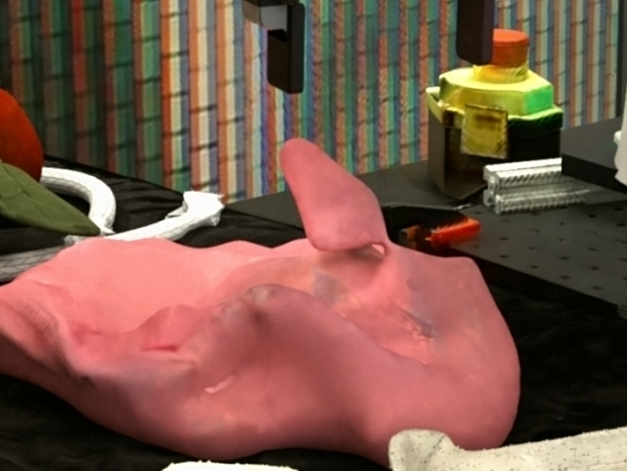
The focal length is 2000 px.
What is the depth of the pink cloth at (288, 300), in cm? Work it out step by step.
Real size ≈ 21.4 cm
Edge pixels: (6, 284), (500, 313)
Size in the image = √((500 - 6)² + (313 - 284)²) = 495 px
Distance = focal length · real size / size in the image = 2000 · 21.4 / 495 = 86.5 cm
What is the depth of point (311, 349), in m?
0.795
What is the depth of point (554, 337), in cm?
94.0
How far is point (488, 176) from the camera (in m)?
1.283
